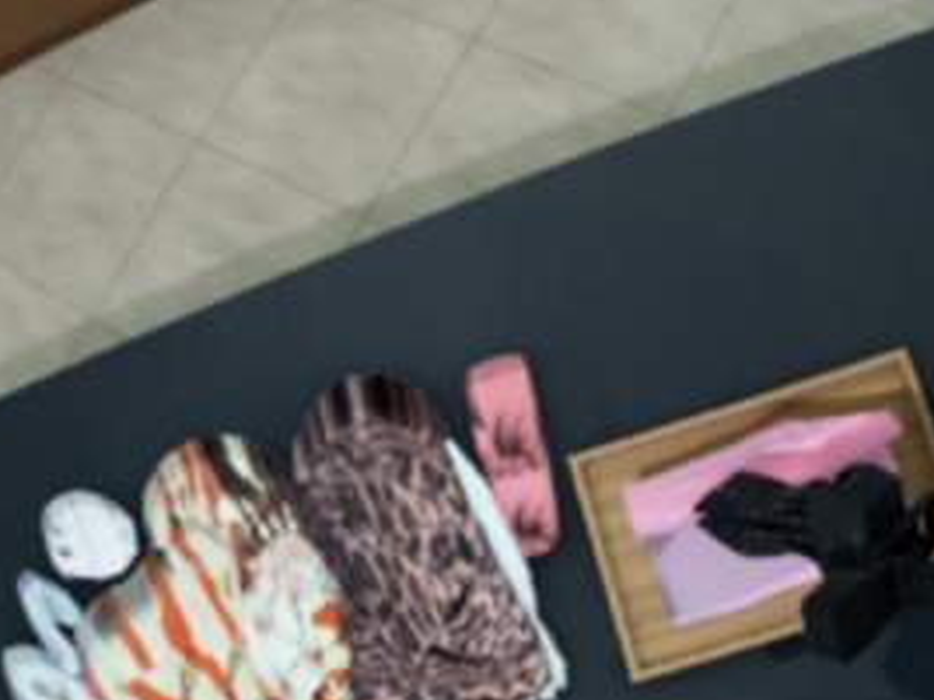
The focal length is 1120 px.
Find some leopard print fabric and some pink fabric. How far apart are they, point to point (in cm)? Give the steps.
Leopard print fabric: pixel (432, 530), depth ≈ 104.6 cm
Pink fabric: pixel (501, 411), depth ≈ 108.1 cm
Offset in the image plane ≈ 12.9 cm
Depth offset = 108.1 - 104.6 = 3.5 cm
Distance = √(offset in the image plane² + depth offset²) = √(12.9² + 3.5²) = 13.4 cm
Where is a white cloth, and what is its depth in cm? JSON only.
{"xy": [54, 694], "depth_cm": 111.0}
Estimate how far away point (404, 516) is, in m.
1.057
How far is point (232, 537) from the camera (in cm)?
111.4
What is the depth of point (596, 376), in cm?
109.4
